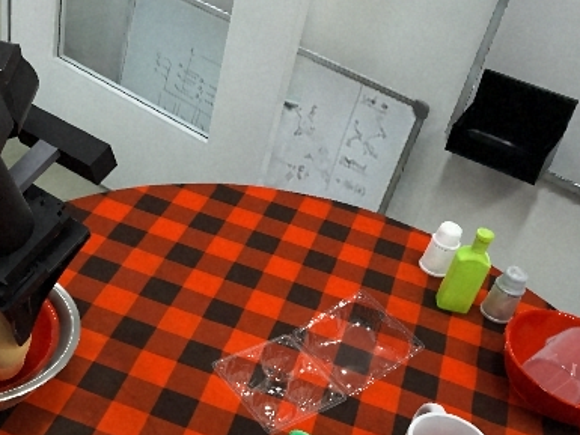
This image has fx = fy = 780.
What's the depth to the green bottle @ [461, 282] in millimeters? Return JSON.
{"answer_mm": 1001}

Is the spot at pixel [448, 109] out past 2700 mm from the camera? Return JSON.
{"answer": false}

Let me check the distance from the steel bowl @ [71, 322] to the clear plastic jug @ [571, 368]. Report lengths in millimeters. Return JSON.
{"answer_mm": 541}

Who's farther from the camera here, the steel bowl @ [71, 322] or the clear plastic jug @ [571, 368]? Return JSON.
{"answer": "clear plastic jug"}

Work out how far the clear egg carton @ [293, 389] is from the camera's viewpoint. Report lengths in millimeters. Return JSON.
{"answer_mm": 836}

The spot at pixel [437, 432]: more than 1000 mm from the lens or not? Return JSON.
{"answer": false}

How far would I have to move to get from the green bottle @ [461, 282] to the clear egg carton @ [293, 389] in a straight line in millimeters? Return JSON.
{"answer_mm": 287}

